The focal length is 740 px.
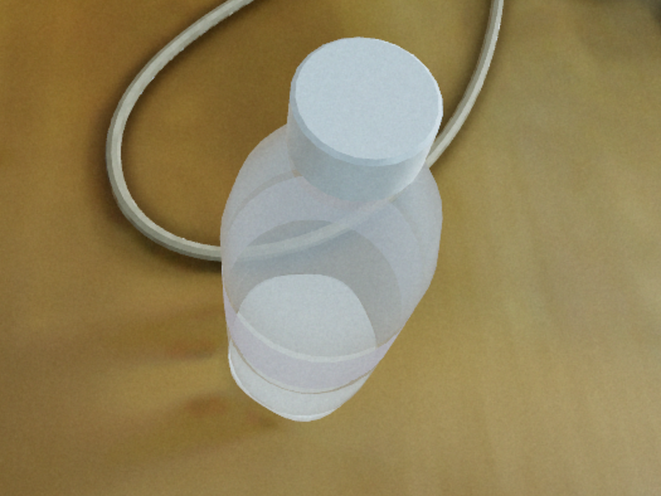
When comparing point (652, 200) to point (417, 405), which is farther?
point (652, 200)

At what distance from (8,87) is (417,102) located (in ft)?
0.99

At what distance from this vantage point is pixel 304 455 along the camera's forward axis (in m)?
0.33

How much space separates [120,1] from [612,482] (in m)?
0.36

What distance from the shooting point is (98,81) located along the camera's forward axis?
39.6 centimetres

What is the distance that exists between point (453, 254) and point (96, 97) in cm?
20.6

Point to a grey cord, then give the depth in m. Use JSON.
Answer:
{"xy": [234, 4], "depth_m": 0.418}

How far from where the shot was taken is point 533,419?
34.8 centimetres

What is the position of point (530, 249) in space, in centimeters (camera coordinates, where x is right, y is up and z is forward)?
(10.6, -0.1, 38.4)

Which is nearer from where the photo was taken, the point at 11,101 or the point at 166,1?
the point at 11,101

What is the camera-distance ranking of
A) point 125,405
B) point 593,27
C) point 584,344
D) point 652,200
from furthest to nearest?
point 593,27
point 652,200
point 584,344
point 125,405

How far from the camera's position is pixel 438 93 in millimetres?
159

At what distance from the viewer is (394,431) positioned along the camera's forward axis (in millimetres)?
340

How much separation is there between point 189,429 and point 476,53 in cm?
26.7

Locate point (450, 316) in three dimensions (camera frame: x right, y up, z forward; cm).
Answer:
(6.0, -3.4, 36.4)

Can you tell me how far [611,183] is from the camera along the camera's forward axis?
0.41 metres

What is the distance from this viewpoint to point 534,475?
338 mm

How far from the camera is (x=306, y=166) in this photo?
16.2 cm
